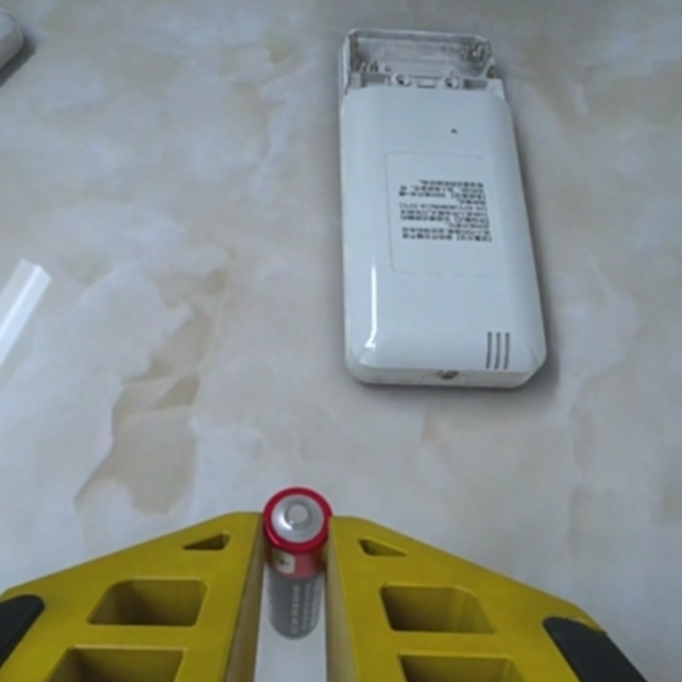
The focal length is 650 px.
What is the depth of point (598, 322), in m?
0.20
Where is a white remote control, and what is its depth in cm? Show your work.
Location: (401, 123)
Edge pixels: (342, 210), (525, 205)
Size in the image = √((525 − 342)² + (210 − 205)²) = 183 px
Actual size ≈ 5.4 cm
Distance from the camera = focal length × actual size ÷ size in the image = 650 × 5.4 ÷ 183 = 19.2 cm
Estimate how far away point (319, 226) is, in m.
0.20
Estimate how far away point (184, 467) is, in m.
0.17
